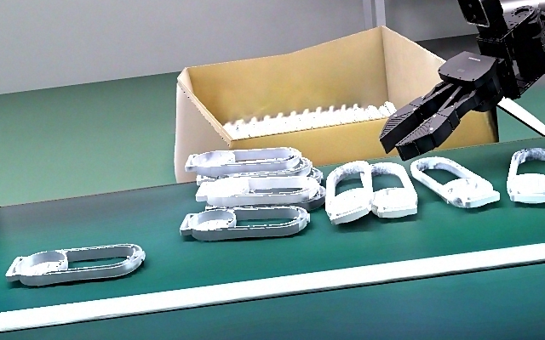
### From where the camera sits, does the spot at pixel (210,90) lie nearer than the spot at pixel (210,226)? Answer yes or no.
no

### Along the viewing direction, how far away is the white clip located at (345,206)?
109.6 centimeters

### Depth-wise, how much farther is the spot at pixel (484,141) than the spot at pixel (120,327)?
40.8 centimeters

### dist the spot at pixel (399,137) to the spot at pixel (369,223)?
13.8 centimeters

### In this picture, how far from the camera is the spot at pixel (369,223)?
106.1 centimeters

